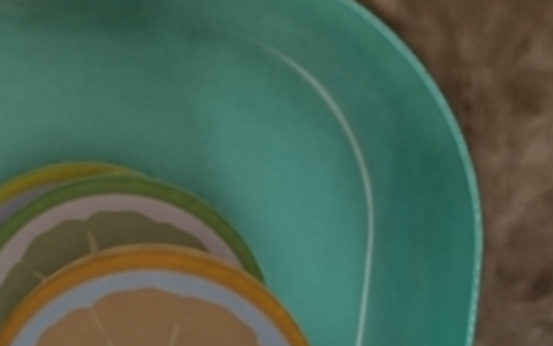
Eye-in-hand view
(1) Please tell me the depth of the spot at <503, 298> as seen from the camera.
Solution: 197 millimetres
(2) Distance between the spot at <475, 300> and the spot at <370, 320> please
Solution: 26 millimetres
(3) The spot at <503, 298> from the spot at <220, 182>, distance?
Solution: 56 millimetres
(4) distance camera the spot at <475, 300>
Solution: 171 millimetres
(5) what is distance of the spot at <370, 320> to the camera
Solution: 192 millimetres
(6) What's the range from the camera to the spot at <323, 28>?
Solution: 174 millimetres
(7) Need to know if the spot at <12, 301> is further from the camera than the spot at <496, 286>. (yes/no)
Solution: no
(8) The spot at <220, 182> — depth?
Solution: 184 millimetres
